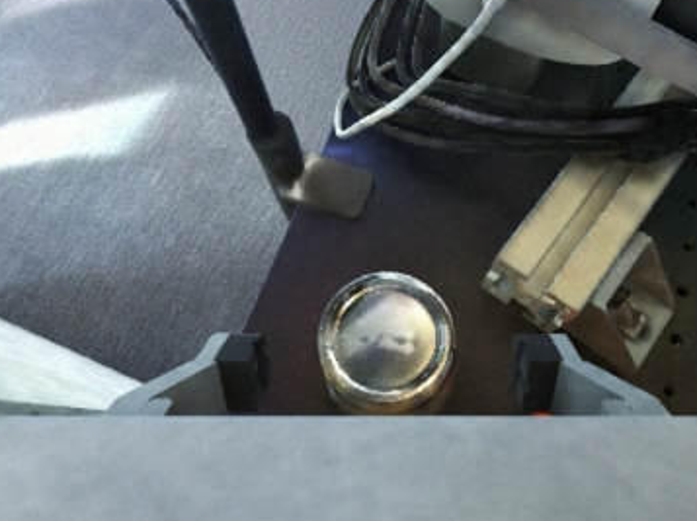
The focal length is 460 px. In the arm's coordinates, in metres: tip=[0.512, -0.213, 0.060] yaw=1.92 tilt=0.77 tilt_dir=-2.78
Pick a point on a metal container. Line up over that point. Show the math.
Metal container: at (369, 332)
Spot straight below the gripper: (390, 358)
Error right in the image ≈ -0.008 m
Error up in the image ≈ 0.009 m
Image right, in the arm's axes = (cos(yaw), sin(yaw)) = (cos(1.92), sin(1.92)) = (-0.342, 0.940)
Image up, in the arm's axes = (-sin(yaw), cos(yaw)) = (-0.940, -0.342)
Move = error right × image right + error up × image up = -0.008 × (-0.342, 0.940) + 0.009 × (-0.940, -0.342) = (-0.006, -0.011) m
Goal = tip + move = (0.512, -0.213) + (-0.006, -0.011) = (0.506, -0.224) m
Length of the move = √((-0.006)² + (-0.011)²) = 0.013 m
Already lined up (within 0.02 m)? 0.013 < 0.02, so yes
